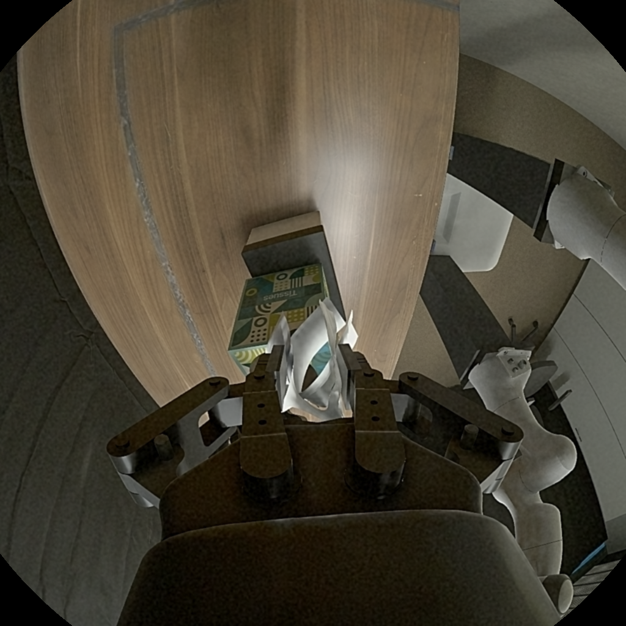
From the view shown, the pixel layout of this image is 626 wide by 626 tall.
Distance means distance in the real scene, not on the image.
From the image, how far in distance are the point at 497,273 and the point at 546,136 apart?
97.2cm

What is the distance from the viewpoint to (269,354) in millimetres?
148

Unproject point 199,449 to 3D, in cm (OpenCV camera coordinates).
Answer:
(-4.2, 5.1, 8.7)

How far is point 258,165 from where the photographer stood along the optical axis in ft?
1.116

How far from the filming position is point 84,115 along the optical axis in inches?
9.29

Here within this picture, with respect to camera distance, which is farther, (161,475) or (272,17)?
(272,17)

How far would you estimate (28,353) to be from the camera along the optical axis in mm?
300

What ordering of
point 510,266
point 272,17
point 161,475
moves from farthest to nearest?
point 510,266
point 272,17
point 161,475

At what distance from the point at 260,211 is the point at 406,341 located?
175.5 centimetres

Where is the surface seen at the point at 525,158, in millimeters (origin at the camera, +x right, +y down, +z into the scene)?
(433, -314, 370)

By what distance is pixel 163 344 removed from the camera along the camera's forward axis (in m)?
0.579

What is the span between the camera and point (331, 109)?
29.0cm

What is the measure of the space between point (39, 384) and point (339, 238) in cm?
63.3

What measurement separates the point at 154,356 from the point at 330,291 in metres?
0.500

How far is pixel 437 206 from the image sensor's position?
384mm

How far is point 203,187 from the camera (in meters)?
0.355
